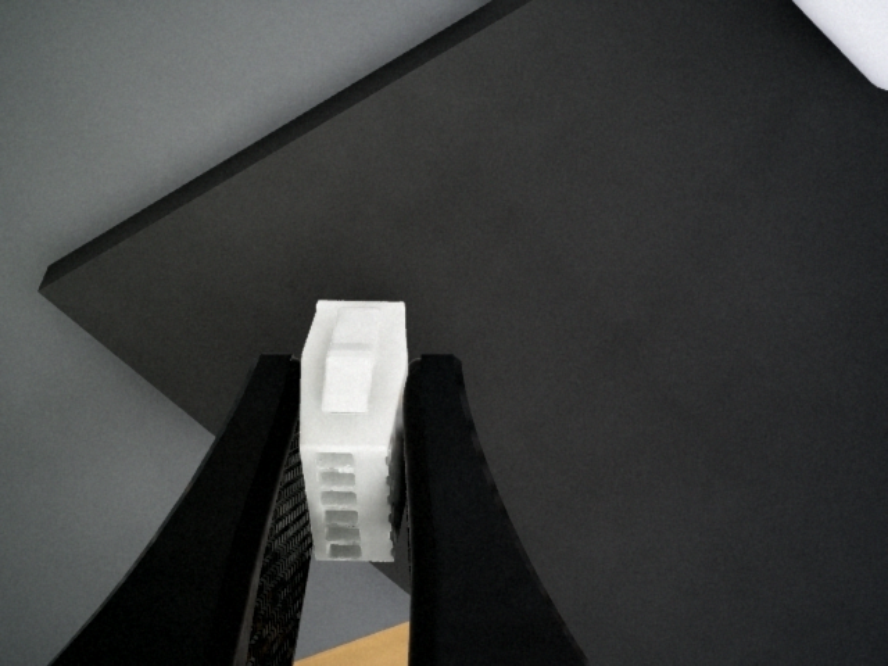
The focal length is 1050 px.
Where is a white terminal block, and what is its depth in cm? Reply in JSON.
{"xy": [360, 397], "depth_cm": 11.7}
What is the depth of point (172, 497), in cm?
22.3
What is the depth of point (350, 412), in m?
0.12
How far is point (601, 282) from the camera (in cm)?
17.2
